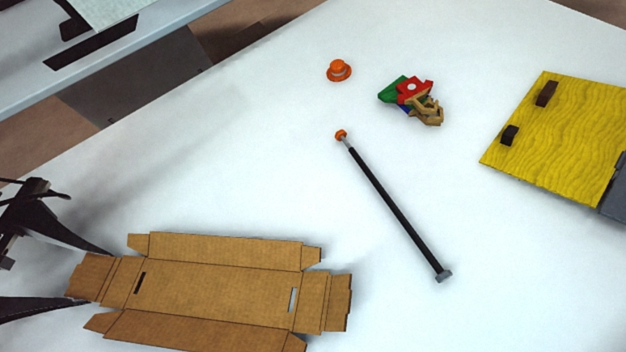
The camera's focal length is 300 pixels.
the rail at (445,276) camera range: 234 mm
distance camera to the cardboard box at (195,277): 310 mm
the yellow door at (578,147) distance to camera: 262 mm
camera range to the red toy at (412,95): 339 mm
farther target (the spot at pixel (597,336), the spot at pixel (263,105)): the spot at pixel (263,105)
